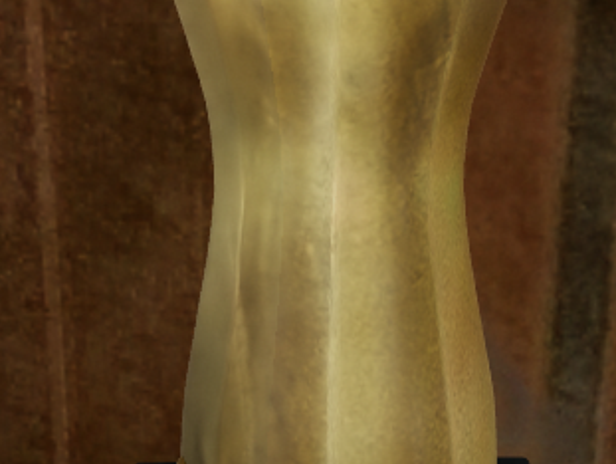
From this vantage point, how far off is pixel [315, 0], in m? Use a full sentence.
Along the camera's viewing axis, pixel [315, 0] is 0.11 m out.
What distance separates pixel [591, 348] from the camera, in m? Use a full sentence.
From where the picture was taken, pixel [591, 348] is about 1.00 m away.
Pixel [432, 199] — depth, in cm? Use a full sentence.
Pixel [432, 199] appears at a camera distance of 12 cm.
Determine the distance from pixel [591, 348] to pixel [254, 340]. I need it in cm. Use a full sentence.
A string stretched from pixel [591, 348] to pixel [254, 340] would measure 91 cm.
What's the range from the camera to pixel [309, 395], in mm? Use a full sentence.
From the viewpoint of this photo, pixel [309, 395] is 119 mm away.
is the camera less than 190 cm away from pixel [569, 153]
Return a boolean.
True
